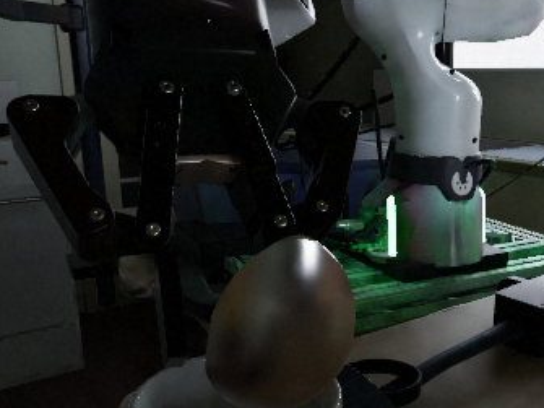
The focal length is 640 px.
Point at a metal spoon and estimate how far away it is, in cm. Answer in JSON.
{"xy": [265, 347], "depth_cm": 16.8}
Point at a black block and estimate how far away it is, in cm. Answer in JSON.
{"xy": [538, 316], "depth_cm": 50.7}
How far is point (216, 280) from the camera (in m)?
0.91
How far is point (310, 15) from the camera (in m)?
0.34
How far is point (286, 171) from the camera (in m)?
0.97
